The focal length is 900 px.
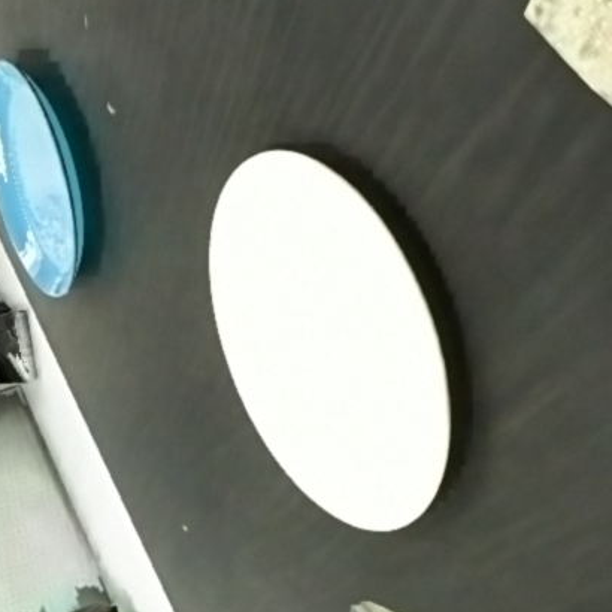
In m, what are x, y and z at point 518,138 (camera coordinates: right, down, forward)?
(0.037, -0.029, 0.158)

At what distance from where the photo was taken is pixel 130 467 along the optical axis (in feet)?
1.27

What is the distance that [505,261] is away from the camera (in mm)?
169

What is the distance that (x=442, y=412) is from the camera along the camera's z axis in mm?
188

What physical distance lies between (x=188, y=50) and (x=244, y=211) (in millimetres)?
50

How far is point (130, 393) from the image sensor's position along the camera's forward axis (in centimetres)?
36.2

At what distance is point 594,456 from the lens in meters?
0.17

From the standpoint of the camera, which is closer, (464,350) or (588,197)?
(588,197)

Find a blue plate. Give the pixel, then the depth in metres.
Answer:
(33, 126), 0.354 metres

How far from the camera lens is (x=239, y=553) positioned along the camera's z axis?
0.31 metres

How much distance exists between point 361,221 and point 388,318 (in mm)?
22

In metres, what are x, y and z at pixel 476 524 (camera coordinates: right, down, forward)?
(0.037, 0.047, 0.200)

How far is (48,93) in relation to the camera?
34.5cm

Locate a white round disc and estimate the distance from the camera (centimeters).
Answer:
(358, 311), 20.8 centimeters

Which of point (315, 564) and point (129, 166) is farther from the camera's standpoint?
point (129, 166)

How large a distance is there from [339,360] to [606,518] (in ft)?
0.24

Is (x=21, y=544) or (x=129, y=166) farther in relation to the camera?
(x=21, y=544)

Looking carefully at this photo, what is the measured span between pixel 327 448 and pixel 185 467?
0.371ft

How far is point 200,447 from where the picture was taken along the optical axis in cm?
31.7
